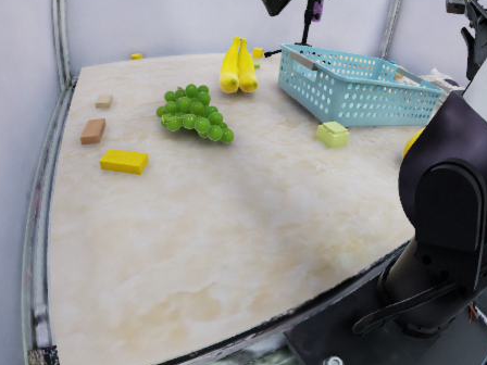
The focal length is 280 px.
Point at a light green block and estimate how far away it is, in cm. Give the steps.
Position in the image: (337, 137)
Opposite edges: (318, 125), (346, 144)
Span in pixels = sqrt((346 - 318)^2 + (144 - 125)^2) = 34 px
Physical span ≈ 4.8 cm
Distance from the camera = focal length * physical span / span in pixels = 280 * 4.8 / 34 = 39.5 cm
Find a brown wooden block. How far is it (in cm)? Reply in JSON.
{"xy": [98, 128], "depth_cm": 31.2}
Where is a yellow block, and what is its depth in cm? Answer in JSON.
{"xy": [117, 160], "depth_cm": 26.6}
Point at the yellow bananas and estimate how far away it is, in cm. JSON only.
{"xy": [235, 71], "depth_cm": 51.0}
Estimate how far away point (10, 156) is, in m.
0.237
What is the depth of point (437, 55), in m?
0.898
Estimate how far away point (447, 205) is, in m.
0.103
